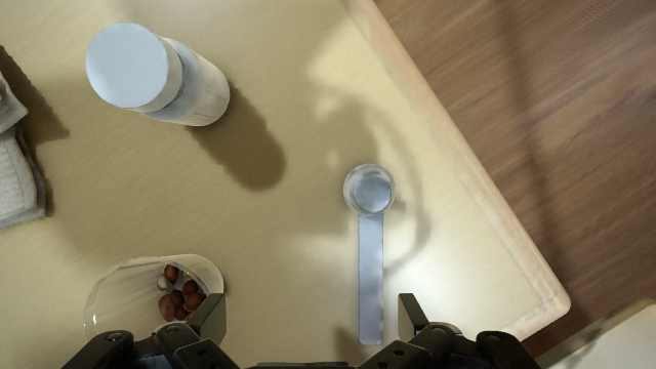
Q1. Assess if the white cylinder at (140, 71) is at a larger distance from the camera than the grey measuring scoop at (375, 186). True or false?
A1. False.

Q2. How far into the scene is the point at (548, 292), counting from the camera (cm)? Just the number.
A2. 29.3

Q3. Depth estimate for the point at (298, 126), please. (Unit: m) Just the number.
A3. 0.287

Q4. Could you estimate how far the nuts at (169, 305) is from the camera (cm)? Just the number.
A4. 29.1

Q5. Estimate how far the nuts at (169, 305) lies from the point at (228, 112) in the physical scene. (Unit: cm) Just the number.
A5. 16.0

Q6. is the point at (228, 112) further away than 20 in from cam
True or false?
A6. False.

